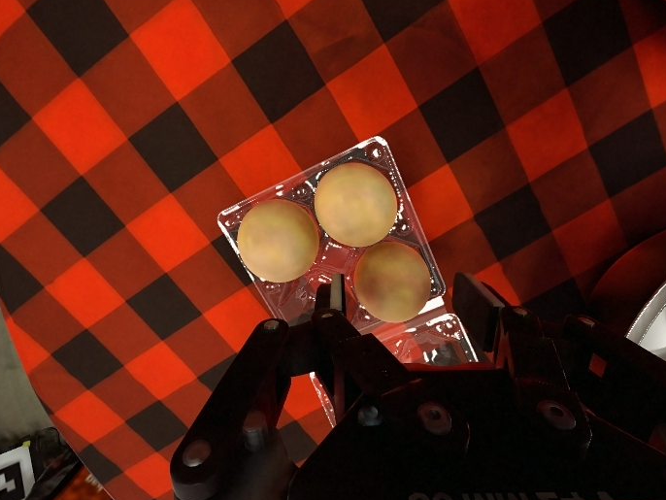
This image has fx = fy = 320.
Q1. How far away does the egg at column 399, row 276 sit from the point where this was shot?
[A] 9.7 cm
[B] 5.9 cm
[C] 15.9 cm
A1. C

Q2. So which is further, pixel column 247, row 465 or pixel column 44, row 10?
[A] pixel column 247, row 465
[B] pixel column 44, row 10
A2. B

Q3. Which of pixel column 470, row 278 and pixel column 572, row 83 is the camera farther from?
[A] pixel column 470, row 278
[B] pixel column 572, row 83
A3. B

Q4. Which one's nearer, pixel column 570, row 456 or pixel column 216, row 164?
[A] pixel column 570, row 456
[B] pixel column 216, row 164
A4. A

